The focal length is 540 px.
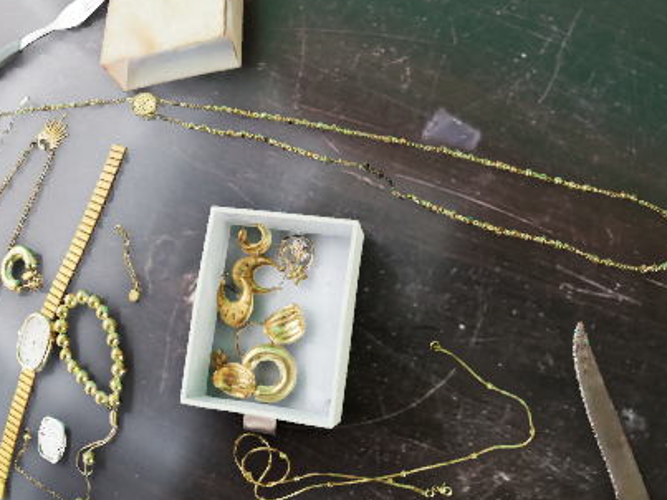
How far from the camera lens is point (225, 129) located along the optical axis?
10.36 inches

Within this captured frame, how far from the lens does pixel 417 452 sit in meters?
0.221

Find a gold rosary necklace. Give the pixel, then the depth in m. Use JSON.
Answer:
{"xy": [143, 106], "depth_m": 0.270}

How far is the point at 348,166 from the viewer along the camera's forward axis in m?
0.252

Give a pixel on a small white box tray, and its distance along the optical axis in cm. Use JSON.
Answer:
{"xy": [328, 293], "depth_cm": 23.9}

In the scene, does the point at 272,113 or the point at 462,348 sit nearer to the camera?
the point at 462,348

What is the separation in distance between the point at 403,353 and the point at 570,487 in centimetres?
9.9

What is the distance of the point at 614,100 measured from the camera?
0.799 feet

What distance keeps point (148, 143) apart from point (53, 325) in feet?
0.345

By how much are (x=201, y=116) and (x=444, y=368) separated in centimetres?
17.2

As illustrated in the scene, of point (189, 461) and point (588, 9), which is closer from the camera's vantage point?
point (189, 461)

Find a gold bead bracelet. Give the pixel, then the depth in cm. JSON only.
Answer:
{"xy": [115, 399], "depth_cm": 23.5}

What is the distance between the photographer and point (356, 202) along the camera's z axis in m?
0.247

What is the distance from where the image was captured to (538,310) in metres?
0.228

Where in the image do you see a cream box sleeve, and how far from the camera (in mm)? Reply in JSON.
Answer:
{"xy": [199, 27], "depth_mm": 243}

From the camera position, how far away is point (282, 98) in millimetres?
263

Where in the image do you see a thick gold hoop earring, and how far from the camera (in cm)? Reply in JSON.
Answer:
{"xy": [268, 348], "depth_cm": 22.8}

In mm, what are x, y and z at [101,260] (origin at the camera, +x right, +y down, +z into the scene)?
(-118, 5, 257)

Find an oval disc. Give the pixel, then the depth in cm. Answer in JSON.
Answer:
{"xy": [55, 432], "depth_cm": 24.0}

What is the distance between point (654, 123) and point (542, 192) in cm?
7.8

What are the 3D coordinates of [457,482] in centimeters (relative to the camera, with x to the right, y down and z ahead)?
(5.3, 10.2, 21.7)

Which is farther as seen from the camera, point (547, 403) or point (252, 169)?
point (252, 169)

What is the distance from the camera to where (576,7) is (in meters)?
0.257
